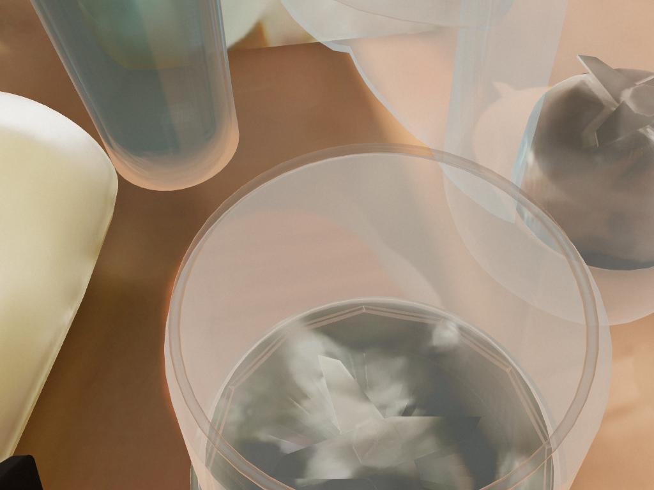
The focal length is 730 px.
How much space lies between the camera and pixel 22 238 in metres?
0.193

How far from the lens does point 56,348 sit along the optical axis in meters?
0.207

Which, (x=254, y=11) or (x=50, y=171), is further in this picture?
(x=254, y=11)

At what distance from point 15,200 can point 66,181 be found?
0.057 ft

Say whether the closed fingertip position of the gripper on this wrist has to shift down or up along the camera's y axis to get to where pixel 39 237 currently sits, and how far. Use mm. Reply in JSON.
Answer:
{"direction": "up", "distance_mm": 37}

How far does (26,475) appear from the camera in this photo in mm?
105

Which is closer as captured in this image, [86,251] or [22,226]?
[22,226]

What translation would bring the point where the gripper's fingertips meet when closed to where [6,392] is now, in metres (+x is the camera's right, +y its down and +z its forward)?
(-0.087, 0.002, 0.074)

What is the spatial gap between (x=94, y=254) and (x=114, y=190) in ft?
0.076

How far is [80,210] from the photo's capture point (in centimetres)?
21.2

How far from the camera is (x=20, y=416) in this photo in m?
0.192

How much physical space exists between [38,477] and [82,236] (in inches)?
4.45

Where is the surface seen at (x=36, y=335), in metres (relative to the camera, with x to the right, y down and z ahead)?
(-0.077, 0.024, 0.194)

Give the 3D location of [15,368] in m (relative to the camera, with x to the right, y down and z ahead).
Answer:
(-0.080, 0.032, 0.187)

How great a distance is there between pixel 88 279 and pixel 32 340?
33mm

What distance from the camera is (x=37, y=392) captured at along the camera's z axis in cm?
20.0

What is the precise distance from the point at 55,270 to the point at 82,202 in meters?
0.023

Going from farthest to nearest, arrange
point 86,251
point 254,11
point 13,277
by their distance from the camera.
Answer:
point 254,11 → point 86,251 → point 13,277

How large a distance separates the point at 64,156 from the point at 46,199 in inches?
0.62

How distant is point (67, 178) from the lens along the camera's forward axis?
20.9 centimetres

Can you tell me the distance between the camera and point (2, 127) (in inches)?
8.03

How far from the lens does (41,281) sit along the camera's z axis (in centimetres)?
19.6

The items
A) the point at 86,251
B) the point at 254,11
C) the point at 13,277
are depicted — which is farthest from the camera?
the point at 254,11

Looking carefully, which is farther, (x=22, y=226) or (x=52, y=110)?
(x=52, y=110)

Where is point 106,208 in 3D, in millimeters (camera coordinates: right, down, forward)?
(-69, -11, 227)

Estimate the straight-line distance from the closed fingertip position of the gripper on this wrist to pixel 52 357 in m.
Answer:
0.127
